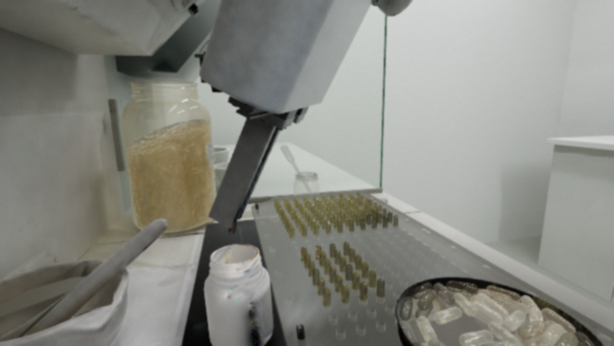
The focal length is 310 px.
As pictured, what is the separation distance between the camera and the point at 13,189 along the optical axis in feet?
1.09

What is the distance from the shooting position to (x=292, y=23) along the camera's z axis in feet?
0.42

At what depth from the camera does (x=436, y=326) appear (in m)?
0.21

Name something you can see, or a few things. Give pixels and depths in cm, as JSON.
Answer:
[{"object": "open white bottle", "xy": [228, 307], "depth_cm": 23.2}]

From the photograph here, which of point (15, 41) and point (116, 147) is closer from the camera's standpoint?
point (15, 41)

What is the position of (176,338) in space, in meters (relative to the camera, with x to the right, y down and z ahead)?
(-0.120, 0.152, 0.289)

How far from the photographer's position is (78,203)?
1.536 ft

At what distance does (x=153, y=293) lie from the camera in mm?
361

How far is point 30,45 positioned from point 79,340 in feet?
1.16

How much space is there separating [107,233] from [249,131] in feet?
1.57

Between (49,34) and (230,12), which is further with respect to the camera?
(49,34)

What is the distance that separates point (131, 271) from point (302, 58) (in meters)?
0.40

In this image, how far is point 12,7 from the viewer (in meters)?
0.26

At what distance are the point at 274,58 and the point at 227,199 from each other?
0.416 ft

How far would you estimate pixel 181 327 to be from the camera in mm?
304

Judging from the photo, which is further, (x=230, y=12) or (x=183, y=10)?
(x=183, y=10)

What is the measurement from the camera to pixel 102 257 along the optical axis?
460 millimetres

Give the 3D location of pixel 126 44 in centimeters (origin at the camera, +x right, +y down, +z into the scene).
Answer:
(-24.4, -17.3, 42.4)
